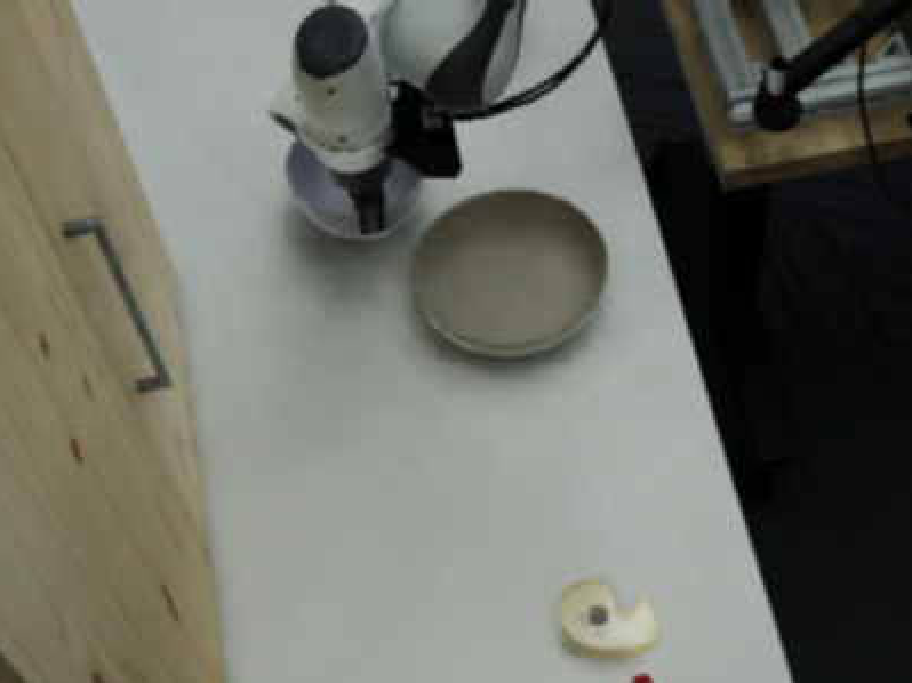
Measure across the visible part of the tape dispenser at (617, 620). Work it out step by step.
Physical span ≈ 9.6 cm
Edges: (557, 620), (657, 620)
Apparent span = 657 - 557 = 100 px
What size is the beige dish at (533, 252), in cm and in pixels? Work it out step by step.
Physical span ≈ 21.7 cm
Edges: (411, 272), (607, 272)
Apparent span = 607 - 411 = 196 px
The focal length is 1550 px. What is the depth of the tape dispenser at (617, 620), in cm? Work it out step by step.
Distance = focal length × physical span / apparent span = 1550 × 9.6 / 100 = 148.8 cm
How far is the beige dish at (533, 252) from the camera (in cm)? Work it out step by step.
Distance = focal length × physical span / apparent span = 1550 × 21.7 / 196 = 171.6 cm
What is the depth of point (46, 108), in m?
1.241
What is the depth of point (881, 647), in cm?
222.7
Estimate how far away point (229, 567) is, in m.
1.626
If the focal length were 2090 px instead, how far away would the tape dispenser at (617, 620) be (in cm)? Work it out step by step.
Distance = focal length × physical span / apparent span = 2090 × 9.6 / 100 = 200.6 cm
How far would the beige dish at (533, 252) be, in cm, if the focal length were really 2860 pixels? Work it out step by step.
Distance = focal length × physical span / apparent span = 2860 × 21.7 / 196 = 316.6 cm
